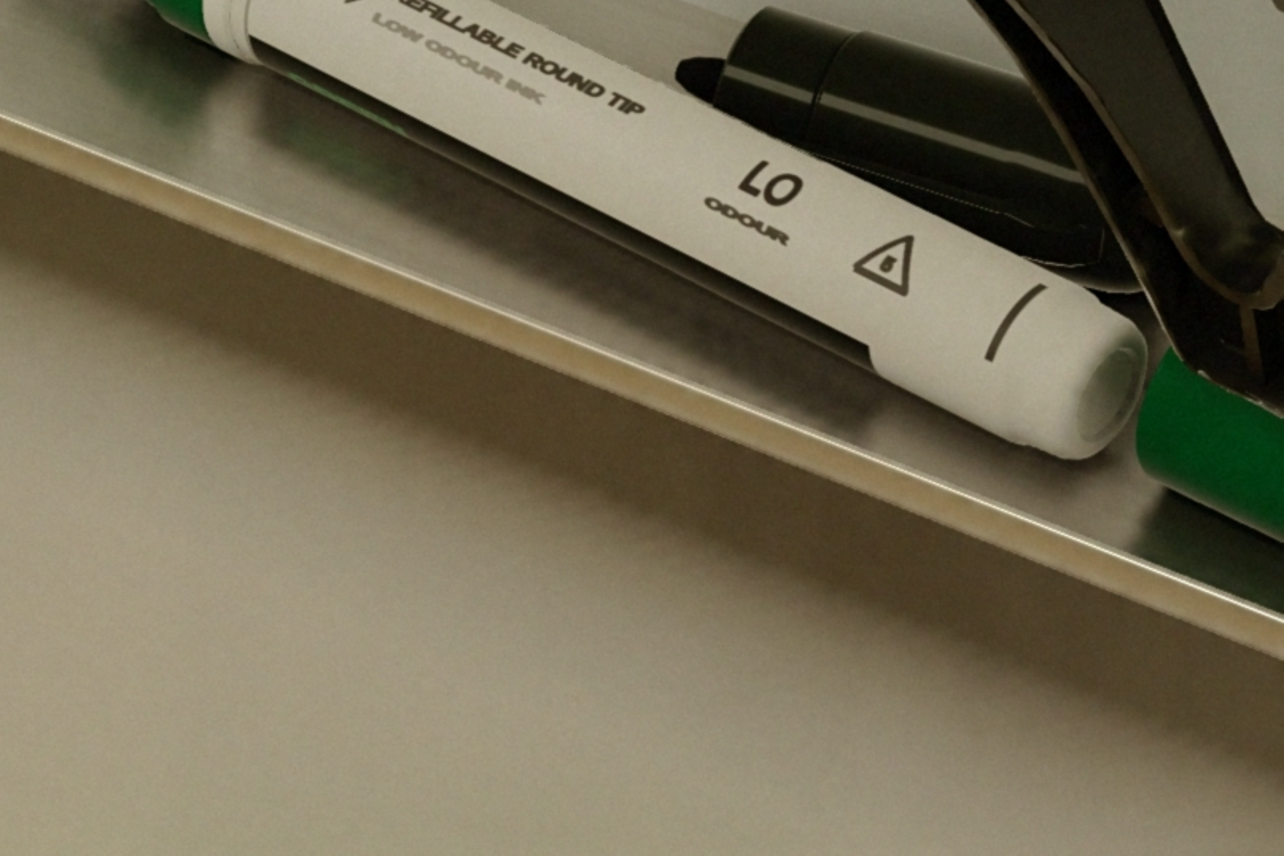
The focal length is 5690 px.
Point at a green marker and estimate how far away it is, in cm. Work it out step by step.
Position in the image: (977, 328)
Edges: (531, 200), (603, 54)
Size in pixels = sqrt((603 - 531)^2 + (200 - 54)^2) = 163 px
Real size: about 1.4 cm
Depth = focal length * real size / size in pixels = 5690 * 1.4 / 163 = 48.9 cm
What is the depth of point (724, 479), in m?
0.586
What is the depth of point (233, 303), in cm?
61.6
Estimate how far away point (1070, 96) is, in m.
0.418
